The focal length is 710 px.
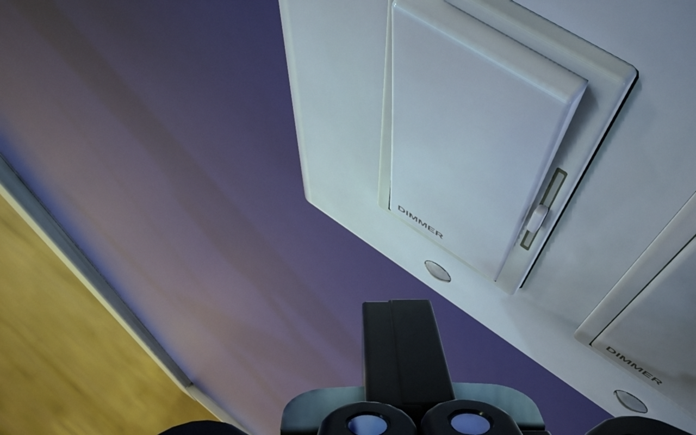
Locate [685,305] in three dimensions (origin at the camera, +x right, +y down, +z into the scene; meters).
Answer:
(0.047, 0.012, 0.099)

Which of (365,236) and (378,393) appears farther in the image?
(365,236)

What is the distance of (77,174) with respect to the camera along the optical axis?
408 millimetres

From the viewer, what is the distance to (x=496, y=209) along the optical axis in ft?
0.370

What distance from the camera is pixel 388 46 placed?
102 millimetres

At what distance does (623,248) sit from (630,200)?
0.012m

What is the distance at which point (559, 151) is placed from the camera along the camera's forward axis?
94 millimetres

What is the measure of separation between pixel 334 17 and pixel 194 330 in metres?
0.526

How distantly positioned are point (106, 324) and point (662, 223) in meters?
1.363

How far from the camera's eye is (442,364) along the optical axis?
10.4 centimetres

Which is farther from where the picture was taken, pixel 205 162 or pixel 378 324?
pixel 205 162

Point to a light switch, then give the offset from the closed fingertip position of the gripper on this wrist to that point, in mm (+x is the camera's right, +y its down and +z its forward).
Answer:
(482,117), offset (9, -38, -37)

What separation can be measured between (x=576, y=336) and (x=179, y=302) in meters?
0.435

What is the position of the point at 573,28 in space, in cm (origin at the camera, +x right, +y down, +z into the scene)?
(2.5, -2.1, 8.1)

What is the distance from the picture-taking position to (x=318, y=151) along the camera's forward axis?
0.497 feet

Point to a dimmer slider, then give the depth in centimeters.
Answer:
(534, 219), 10.7 centimeters

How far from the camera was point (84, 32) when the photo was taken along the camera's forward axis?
0.698 ft

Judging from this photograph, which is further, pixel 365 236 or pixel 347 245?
pixel 347 245

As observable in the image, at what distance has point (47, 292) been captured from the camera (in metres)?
1.384
